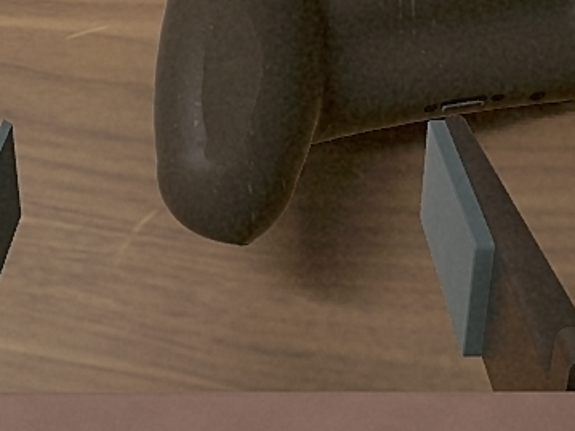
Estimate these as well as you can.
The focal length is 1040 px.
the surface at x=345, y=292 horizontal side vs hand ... right
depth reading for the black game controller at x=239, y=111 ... 23.3 cm
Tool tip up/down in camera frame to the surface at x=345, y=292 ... down
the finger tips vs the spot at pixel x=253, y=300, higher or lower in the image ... higher
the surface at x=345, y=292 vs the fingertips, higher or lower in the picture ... lower
